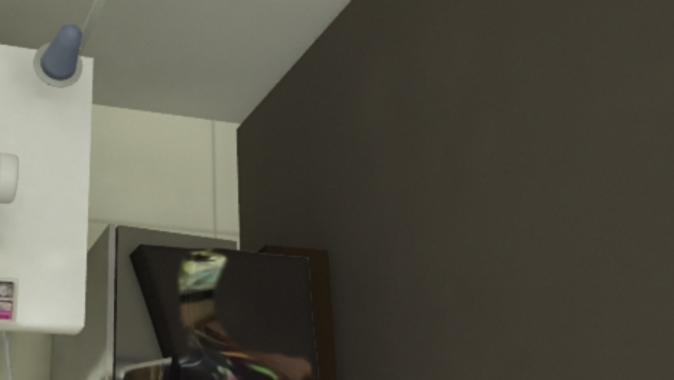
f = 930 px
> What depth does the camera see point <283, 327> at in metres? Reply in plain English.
Seen from the camera, point <283, 327> lies at a depth of 1.85 meters.
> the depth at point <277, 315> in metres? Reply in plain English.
From the lens, point <277, 315> is about 1.85 meters away.
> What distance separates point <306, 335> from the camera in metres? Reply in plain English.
Point <306, 335> is at a depth of 1.88 meters.
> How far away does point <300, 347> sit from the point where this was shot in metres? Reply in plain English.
The z-distance from the camera to point <300, 347> is 1.86 meters.
